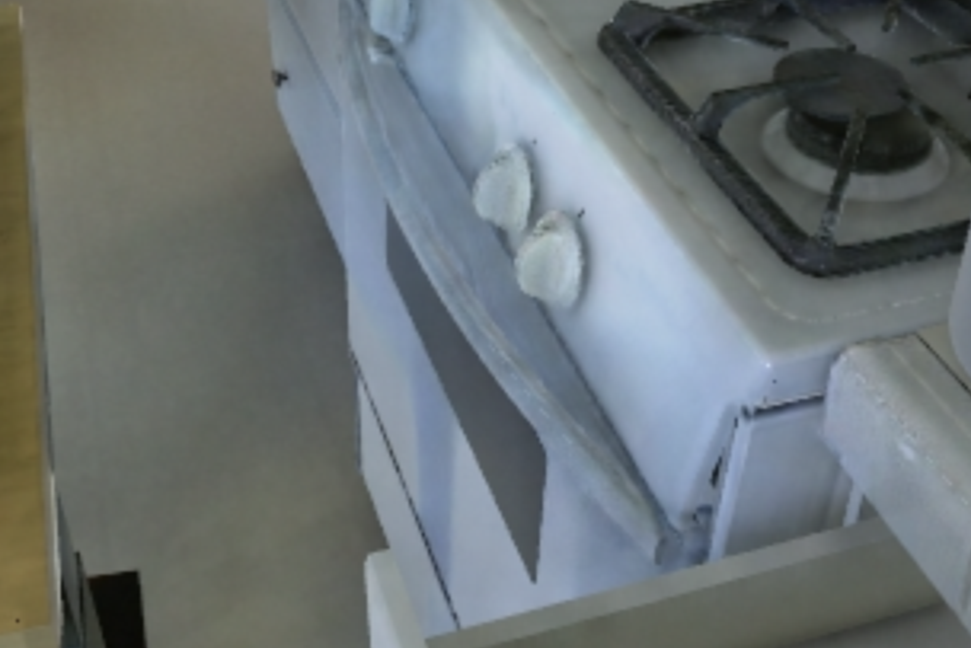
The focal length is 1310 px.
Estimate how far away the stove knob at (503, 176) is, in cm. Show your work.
Physical span ~ 5.4 cm
Opposite edges: (503, 146), (503, 229)
Apparent span = 229 - 146 = 83 px
Depth = focal length * physical span / apparent span = 1310 * 5.4 / 83 = 85.2 cm
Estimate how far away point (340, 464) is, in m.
1.756
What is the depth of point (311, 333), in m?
1.966
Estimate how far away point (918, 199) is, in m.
0.745
